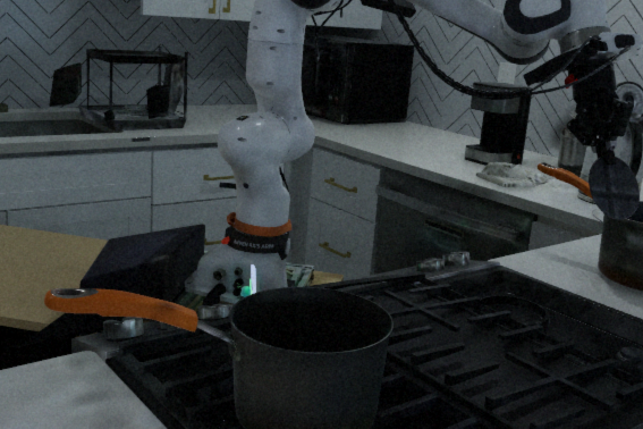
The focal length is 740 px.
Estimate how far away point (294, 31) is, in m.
1.413
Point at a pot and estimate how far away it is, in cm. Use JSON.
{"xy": [271, 341], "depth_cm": 82.7}
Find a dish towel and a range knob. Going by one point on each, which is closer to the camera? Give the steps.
Dish towel: at (500, 168), depth ≈ 212.2 cm
Range knob: at (128, 327), depth ≈ 98.2 cm
Comparison: 98.2 < 212.2
Closer: range knob
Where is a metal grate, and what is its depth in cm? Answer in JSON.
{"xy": [430, 353], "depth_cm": 90.0}
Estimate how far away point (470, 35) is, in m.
2.863
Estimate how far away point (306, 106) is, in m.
3.036
